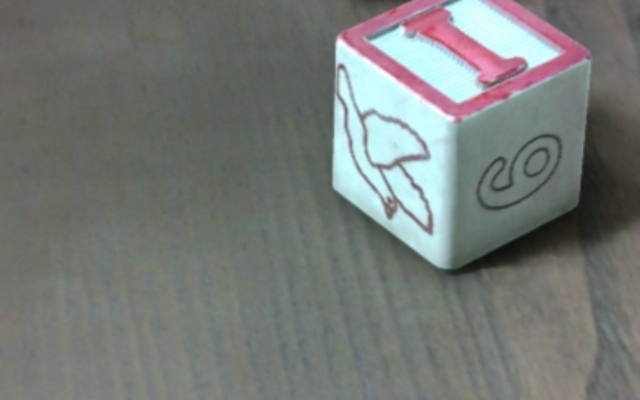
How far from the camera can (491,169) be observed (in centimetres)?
46.1

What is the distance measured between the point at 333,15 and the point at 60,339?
0.324ft

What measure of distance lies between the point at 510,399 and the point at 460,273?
0.100 feet

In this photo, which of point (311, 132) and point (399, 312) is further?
point (311, 132)

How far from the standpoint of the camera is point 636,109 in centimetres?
50.5

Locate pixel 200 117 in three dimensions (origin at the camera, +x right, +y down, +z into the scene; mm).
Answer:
(-20, -14, 501)

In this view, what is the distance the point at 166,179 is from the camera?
487 millimetres

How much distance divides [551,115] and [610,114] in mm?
42

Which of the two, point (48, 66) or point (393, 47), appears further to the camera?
point (48, 66)

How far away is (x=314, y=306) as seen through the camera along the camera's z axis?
0.462m

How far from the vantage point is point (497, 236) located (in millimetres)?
471

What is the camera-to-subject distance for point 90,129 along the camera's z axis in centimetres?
49.8

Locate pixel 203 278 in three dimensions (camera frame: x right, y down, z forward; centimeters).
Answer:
(-1.8, 1.2, 46.7)

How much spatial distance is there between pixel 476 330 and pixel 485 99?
36 mm

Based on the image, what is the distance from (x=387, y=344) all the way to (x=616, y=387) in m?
0.036

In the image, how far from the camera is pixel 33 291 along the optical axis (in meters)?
0.464

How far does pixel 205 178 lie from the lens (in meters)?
0.488

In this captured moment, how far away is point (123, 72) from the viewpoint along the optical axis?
20.13 inches

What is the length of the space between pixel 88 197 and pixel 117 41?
45mm

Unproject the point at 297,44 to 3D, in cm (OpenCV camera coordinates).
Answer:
(-0.4, -2.7, 51.9)

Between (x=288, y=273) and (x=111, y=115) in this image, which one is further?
(x=111, y=115)
